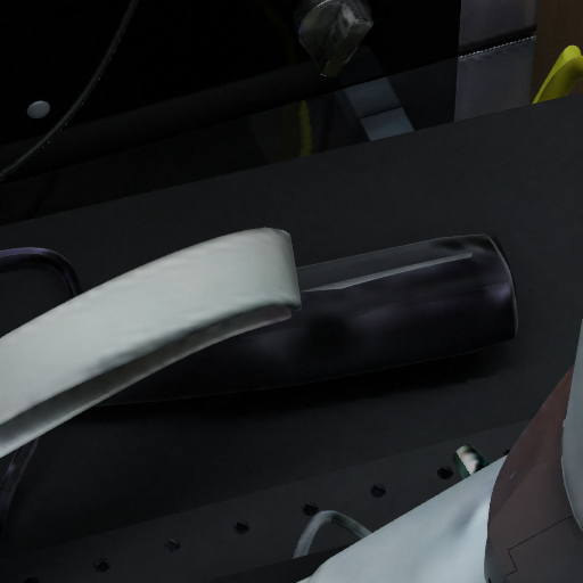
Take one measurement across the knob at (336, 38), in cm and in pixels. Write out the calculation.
Physical span ≈ 3.2 cm
Opposite edges: (298, 38), (363, 38)
Span in the image = 363 - 298 = 65 px
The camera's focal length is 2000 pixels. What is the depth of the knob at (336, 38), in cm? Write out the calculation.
Distance from the camera = focal length · physical span / span in the image = 2000 · 3.2 / 65 = 98.5 cm
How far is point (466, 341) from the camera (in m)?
0.737
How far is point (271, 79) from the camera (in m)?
0.997
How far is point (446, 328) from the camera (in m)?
0.734
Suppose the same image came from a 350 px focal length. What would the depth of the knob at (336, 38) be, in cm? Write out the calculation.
Distance from the camera = focal length · physical span / span in the image = 350 · 3.2 / 65 = 17.2 cm
